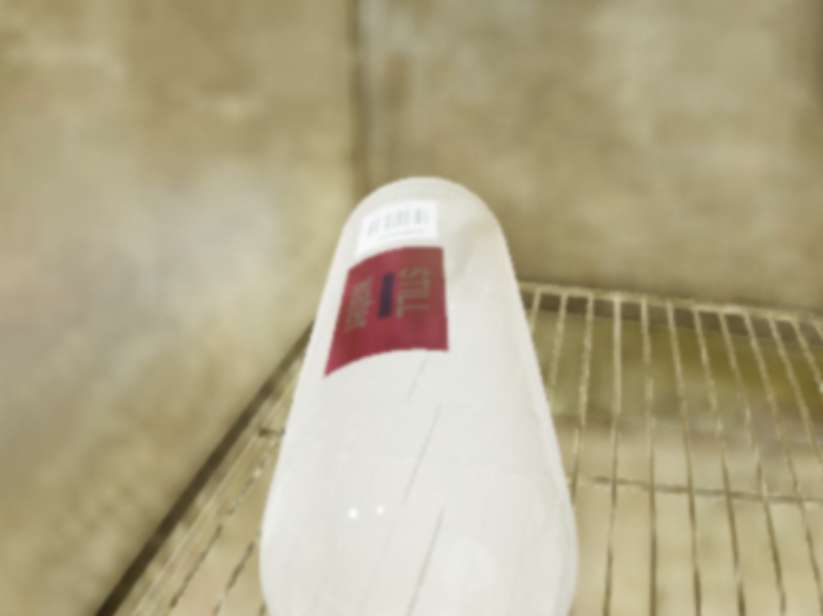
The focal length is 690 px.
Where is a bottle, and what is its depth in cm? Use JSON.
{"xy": [458, 458], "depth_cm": 10.6}
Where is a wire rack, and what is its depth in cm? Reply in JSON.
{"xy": [634, 486], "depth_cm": 18.5}
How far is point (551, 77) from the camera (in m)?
0.255
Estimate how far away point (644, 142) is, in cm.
26.0
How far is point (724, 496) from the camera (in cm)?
18.0
